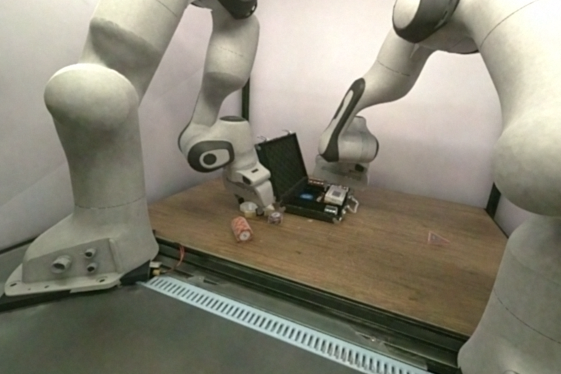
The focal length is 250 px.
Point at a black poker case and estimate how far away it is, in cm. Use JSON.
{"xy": [280, 162], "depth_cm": 89.5}
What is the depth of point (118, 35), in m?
0.405
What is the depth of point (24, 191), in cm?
55.6
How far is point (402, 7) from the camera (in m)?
0.412
